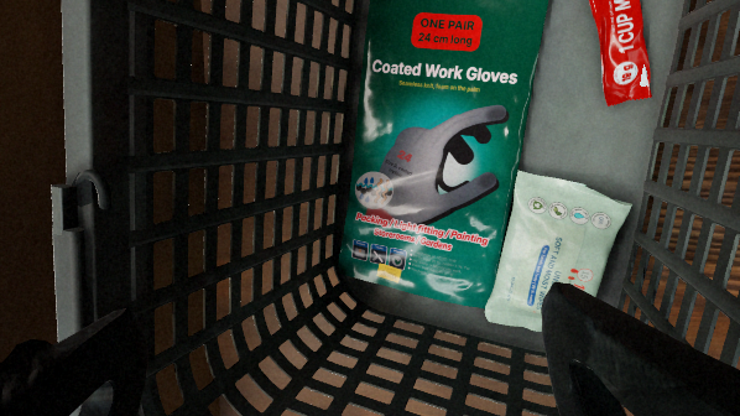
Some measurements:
With respect to the gripper, is the grey plastic basket at pixel (92, 249) located on the left or on the right? Tell me briefly.
Answer: Pretty sure it's left.
left/right + up/down from the gripper axis to the green glove package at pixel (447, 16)
Tell me briefly.
Answer: 3.5 in right and 1.3 in up should do it.
Move the end effector until it points at the surface at (580, 3) — how far in each direction, sideways and vertical? Tell me briefly.
Answer: Adjust 7.0 in right and 1.8 in up.
Give me the side offset to the wet wipes pack at pixel (546, 224), measured from the fingertips. Tell me briefly.
Answer: It's 6.1 in right.
Say how far the tool tip is from the surface at (451, 66). Tell me briefly.
Answer: The surface at (451, 66) is 11.6 in away.
Right or left: which way to slide the gripper toward the surface at (624, 294)? Tell me briefly.
Answer: Easy: right.
How far must I push the gripper forward so the fingertips line up with the grey plastic basket at pixel (92, 249)? Tell me briefly.
Answer: Roughly 3.6 in.
